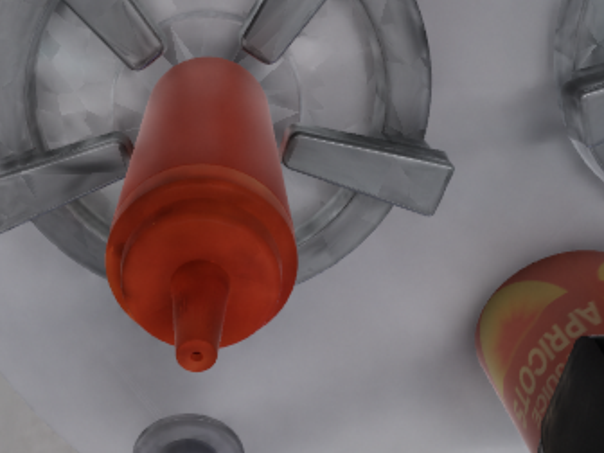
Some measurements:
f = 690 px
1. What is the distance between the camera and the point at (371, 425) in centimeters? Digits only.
27.5
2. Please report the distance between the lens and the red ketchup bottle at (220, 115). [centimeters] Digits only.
14.6
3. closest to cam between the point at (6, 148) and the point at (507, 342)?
point at (6, 148)
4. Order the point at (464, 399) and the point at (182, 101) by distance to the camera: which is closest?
point at (182, 101)
